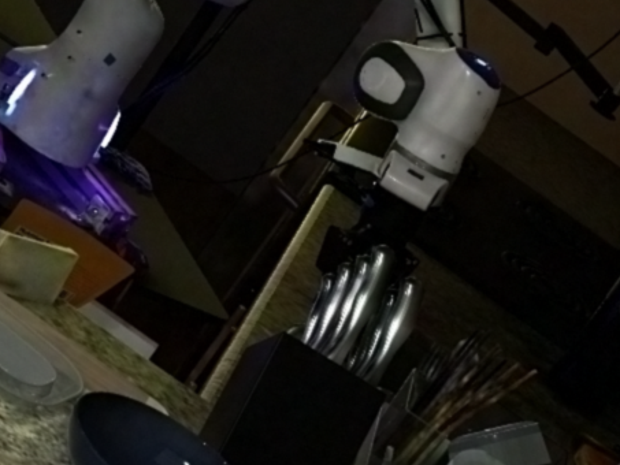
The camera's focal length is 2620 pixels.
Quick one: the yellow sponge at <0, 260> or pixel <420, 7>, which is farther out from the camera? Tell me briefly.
Looks like pixel <420, 7>.

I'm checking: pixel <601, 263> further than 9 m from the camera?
No.

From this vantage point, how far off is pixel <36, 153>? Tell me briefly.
Depth: 3.61 m.

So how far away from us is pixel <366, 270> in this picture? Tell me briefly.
Roughly 2.67 m.

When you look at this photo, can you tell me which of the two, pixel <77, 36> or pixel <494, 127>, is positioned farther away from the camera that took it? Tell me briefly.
Pixel <494, 127>, I'd say.

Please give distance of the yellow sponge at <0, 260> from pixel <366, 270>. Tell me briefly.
I get 0.42 m.

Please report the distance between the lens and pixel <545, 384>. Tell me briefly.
Close to 3.80 m.

